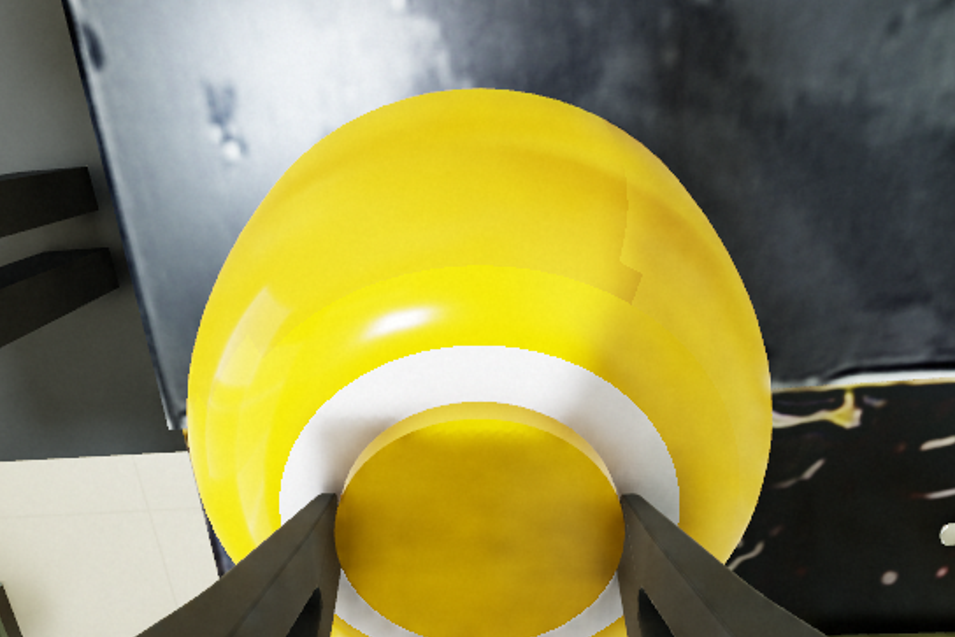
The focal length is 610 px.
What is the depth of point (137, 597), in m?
1.194
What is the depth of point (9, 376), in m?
0.772
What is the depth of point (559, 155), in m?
0.106
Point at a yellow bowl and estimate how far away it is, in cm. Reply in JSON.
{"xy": [516, 307], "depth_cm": 9.1}
